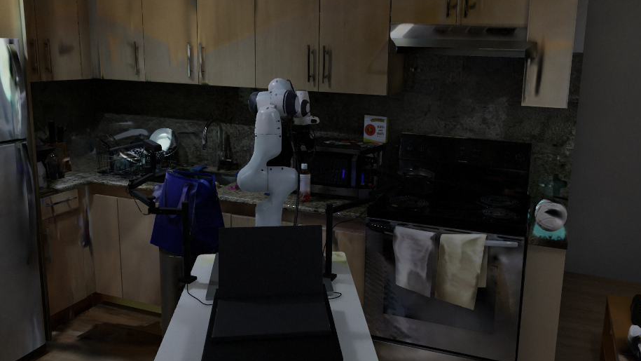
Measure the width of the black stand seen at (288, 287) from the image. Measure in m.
0.34
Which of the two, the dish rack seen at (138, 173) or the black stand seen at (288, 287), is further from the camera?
dish rack
